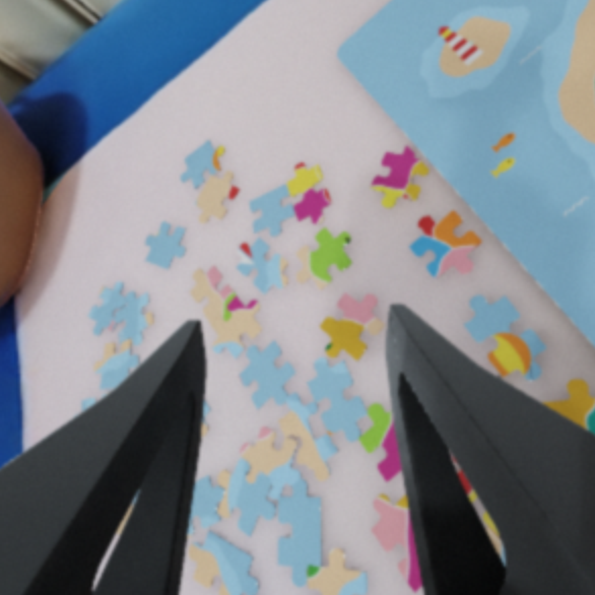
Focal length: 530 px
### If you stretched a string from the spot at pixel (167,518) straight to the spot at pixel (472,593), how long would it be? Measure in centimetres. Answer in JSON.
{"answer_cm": 5.2}

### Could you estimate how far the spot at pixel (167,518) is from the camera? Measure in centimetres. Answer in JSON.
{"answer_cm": 9.8}

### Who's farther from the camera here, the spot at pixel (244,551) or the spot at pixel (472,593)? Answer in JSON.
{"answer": "spot at pixel (244,551)"}

